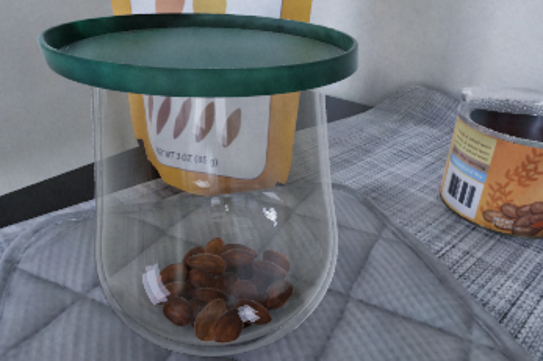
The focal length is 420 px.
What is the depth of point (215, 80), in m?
0.092
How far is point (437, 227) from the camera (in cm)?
26.6
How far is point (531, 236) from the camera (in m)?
0.256
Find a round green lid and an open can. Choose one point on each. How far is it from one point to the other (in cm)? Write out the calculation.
Round green lid: at (301, 52), depth: about 13.3 cm
Open can: at (520, 197), depth: about 24.6 cm
Difference in the image plane: about 13.6 cm
Depth difference = 24.6 - 13.3 = 11.3 cm
Distance = sqrt(difference in the image plane^2 + depth difference^2) = sqrt(13.6^2 + 11.3^2) = 17.7 cm
